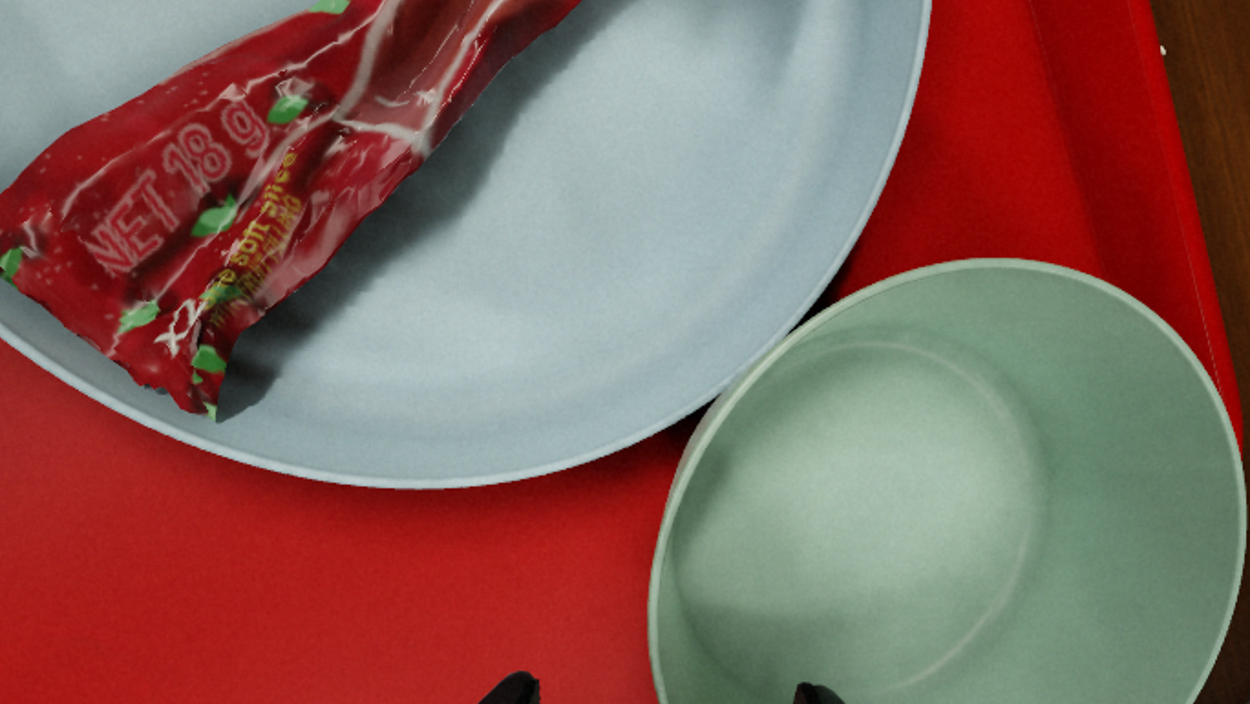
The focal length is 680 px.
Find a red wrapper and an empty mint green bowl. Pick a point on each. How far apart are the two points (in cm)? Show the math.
Red wrapper: pixel (220, 192), depth ≈ 11.7 cm
Empty mint green bowl: pixel (834, 536), depth ≈ 16.7 cm
Difference in the image plane ≈ 13.5 cm
Depth difference = 16.7 - 11.7 = 5.0 cm
Distance = √(difference in the image plane² + depth difference²) = √(13.5² + 5.0²) = 14.4 cm
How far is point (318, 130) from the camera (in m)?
0.116
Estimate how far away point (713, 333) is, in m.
0.146
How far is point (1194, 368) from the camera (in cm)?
12.4
